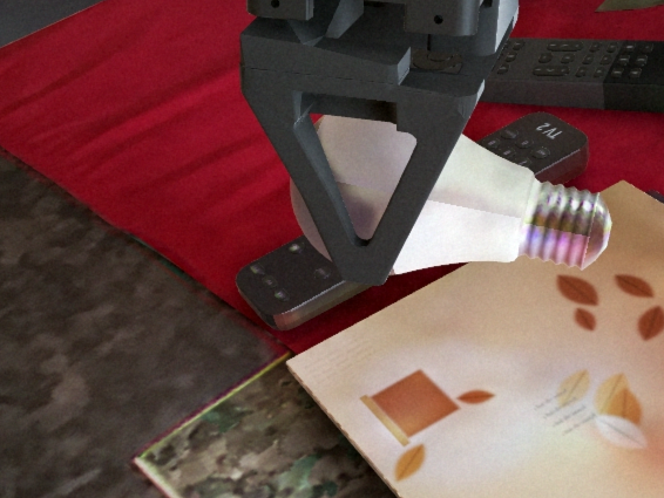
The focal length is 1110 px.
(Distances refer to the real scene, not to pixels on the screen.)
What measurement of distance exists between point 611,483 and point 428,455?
6.0 centimetres

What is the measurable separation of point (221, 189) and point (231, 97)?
9.1 cm

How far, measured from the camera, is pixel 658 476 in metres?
0.340

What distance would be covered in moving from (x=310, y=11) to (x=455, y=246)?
94mm

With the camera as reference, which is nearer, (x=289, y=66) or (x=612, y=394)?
(x=289, y=66)

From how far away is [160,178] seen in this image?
0.563 m

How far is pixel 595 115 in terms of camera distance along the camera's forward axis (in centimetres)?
52.9

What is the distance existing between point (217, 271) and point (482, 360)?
14.2 cm

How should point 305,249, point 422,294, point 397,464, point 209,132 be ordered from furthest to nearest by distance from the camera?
point 209,132 → point 305,249 → point 422,294 → point 397,464

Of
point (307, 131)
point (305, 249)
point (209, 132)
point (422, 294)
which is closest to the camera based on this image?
point (307, 131)

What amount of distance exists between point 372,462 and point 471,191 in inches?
3.79

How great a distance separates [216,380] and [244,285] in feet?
0.138

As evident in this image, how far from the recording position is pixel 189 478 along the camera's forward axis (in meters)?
0.400

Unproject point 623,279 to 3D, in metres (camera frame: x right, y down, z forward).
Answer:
(0.110, 0.011, 0.415)

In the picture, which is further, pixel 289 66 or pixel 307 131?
pixel 307 131

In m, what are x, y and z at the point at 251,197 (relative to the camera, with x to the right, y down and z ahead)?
(-0.038, -0.025, 0.531)

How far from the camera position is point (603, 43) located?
0.549 m

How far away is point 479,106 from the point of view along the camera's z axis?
55.6 centimetres

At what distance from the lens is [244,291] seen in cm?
45.4

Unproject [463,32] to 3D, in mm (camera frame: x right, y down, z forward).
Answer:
(35, -57, 293)

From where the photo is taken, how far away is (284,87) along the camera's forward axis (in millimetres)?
311

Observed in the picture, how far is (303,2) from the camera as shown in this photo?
11.84 inches
